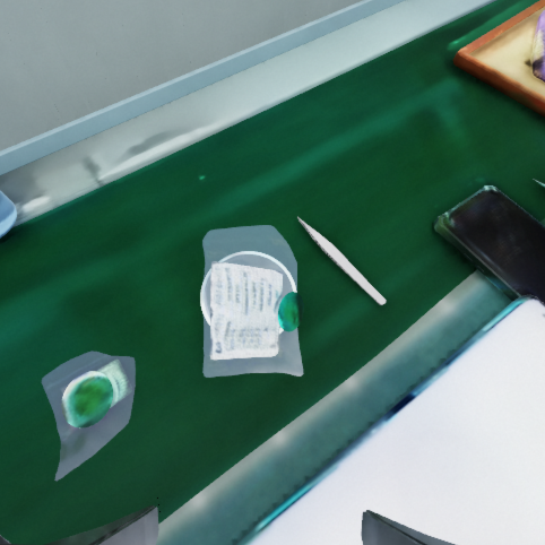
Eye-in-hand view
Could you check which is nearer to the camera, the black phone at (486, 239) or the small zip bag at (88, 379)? the small zip bag
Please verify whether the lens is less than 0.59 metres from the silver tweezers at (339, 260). yep
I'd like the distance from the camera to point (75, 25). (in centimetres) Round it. approximately 27 centimetres
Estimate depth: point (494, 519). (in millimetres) approximately 256 millimetres
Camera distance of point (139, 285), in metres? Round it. approximately 0.32 metres
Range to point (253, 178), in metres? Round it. approximately 0.37 metres
